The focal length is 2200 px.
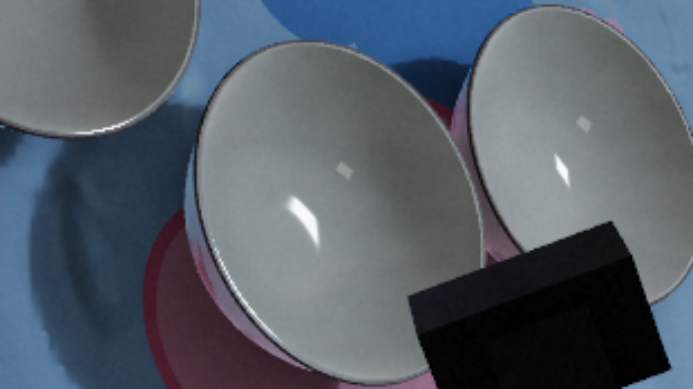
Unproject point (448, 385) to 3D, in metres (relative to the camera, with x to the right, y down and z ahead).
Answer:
(0.019, 0.035, 0.405)

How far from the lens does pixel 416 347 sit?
559 mm

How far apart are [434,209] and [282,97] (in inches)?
2.00

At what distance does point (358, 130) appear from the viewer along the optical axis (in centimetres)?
58.2

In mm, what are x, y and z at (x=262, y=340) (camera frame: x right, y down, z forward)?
(-20, 35, 529)

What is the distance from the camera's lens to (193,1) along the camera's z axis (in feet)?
1.771

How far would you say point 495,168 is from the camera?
2.060 feet

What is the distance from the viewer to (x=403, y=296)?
0.576 m

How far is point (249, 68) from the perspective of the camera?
54.7 centimetres

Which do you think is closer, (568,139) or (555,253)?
(555,253)

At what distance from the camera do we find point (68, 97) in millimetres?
534

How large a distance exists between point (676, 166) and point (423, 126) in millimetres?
99

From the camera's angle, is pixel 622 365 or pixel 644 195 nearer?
pixel 622 365

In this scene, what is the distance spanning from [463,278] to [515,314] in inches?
0.85

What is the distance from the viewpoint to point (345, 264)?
579 mm

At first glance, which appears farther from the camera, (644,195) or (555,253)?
(644,195)

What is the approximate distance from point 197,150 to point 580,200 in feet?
0.518
